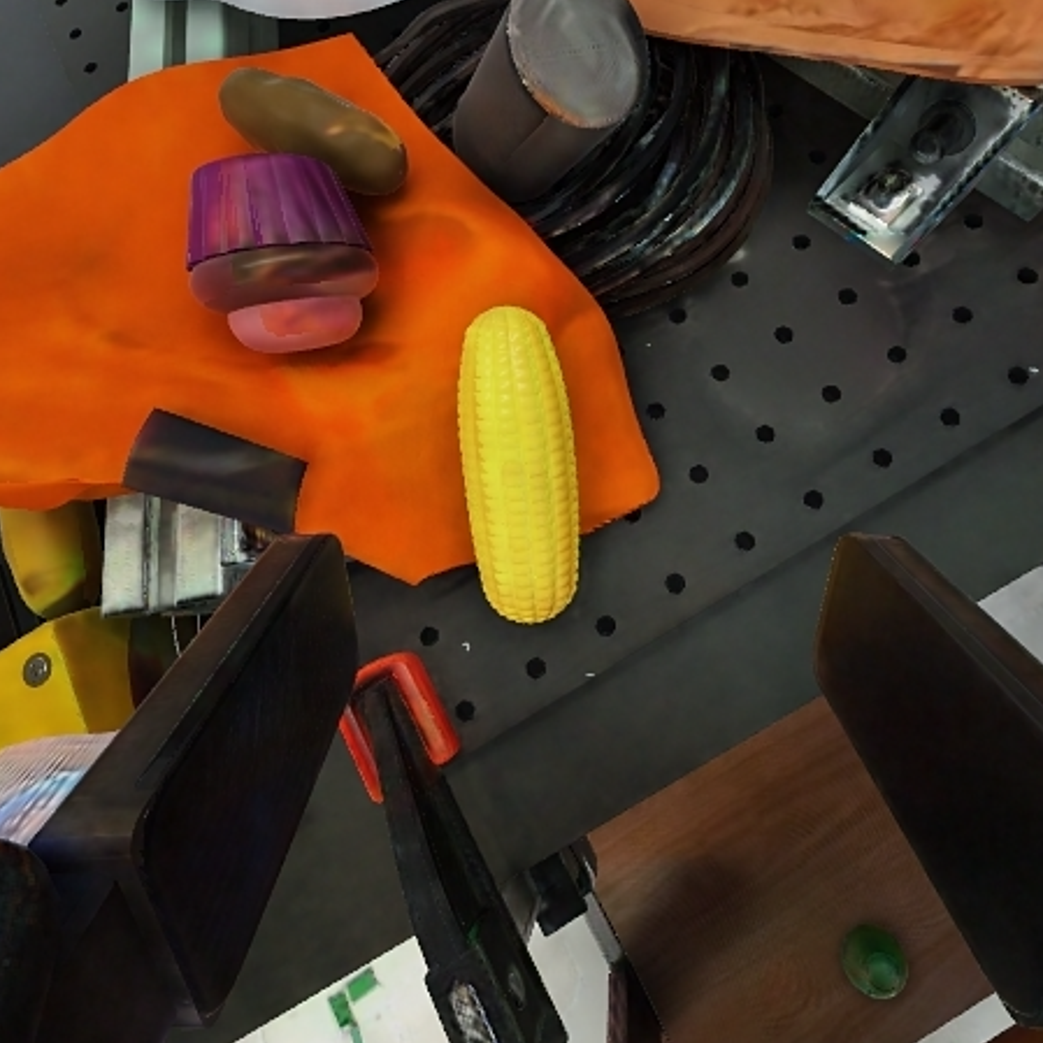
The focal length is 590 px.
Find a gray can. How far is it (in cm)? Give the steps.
Location: (540, 112)
Endpoints: (485, 53), (622, 121)
Size in the image = sqrt((622 - 485)^2 + (121 - 53)^2) = 153 px
True size: about 4.4 cm
Distance from the camera = focal length * true size / size in the image = 590 * 4.4 / 153 = 17.0 cm
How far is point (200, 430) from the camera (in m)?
0.14
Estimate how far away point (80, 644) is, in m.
0.16
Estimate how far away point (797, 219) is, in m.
0.21
